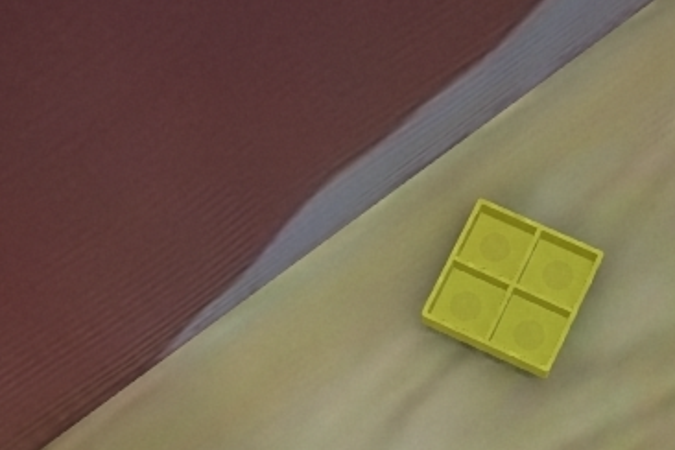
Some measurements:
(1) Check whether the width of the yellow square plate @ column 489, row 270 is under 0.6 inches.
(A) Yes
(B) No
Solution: (B) No
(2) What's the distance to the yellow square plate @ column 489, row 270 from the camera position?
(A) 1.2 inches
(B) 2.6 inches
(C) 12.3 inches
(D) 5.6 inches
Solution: (C) 12.3 inches
